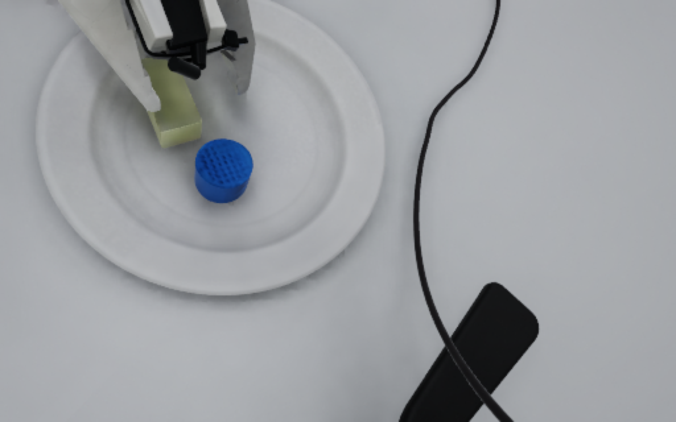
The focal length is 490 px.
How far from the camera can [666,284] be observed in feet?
1.02

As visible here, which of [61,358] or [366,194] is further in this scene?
[366,194]

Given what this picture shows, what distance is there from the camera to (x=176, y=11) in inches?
5.74

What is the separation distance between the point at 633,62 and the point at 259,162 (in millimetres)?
300

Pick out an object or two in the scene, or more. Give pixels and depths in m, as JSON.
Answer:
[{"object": "blue cylinder", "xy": [230, 157], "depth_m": 0.230}, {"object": "black cable", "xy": [460, 364], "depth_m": 0.164}]

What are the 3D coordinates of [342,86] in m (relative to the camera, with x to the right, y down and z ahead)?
(0.003, -0.071, 0.277)

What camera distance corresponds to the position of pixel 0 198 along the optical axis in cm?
21.9

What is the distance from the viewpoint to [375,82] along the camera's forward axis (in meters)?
0.30

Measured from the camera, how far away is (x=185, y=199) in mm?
241

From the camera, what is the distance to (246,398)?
0.22 m

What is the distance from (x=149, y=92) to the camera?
7.91 inches

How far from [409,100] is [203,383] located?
196mm

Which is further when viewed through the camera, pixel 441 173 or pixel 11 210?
pixel 441 173

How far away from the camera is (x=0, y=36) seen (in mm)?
242

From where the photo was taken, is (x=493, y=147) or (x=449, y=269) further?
(x=493, y=147)

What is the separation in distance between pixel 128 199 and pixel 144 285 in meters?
0.04

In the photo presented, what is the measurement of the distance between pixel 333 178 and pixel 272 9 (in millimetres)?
103

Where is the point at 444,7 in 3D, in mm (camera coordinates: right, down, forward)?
(72, -139, 332)
